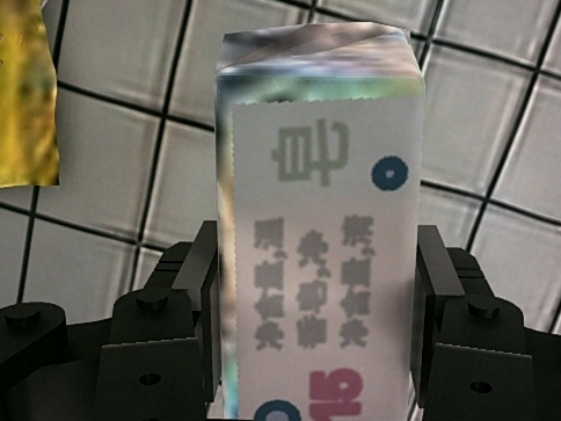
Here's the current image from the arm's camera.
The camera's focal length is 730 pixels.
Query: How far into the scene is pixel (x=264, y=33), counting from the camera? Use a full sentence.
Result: From the viewpoint of this photo, pixel (x=264, y=33) is 5.3 inches away.
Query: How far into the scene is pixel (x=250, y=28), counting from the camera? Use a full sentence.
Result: From the viewpoint of this photo, pixel (x=250, y=28) is 9.0 inches away.
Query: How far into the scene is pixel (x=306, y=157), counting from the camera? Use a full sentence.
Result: From the viewpoint of this photo, pixel (x=306, y=157) is 4.8 inches away.
